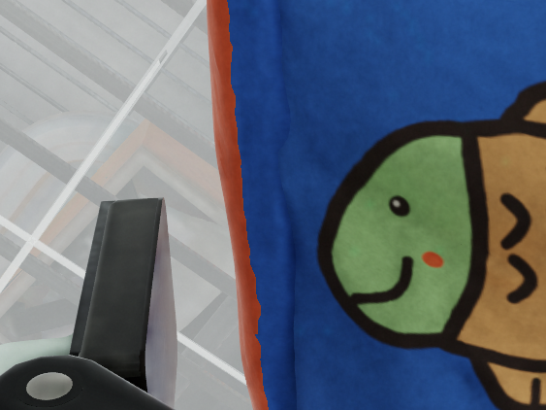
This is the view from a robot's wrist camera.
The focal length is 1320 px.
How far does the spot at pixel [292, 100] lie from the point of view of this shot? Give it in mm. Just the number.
161

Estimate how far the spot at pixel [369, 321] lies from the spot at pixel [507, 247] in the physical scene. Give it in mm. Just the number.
19

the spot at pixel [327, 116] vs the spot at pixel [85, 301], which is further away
spot at pixel [327, 116]

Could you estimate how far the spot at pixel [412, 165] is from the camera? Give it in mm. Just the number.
154

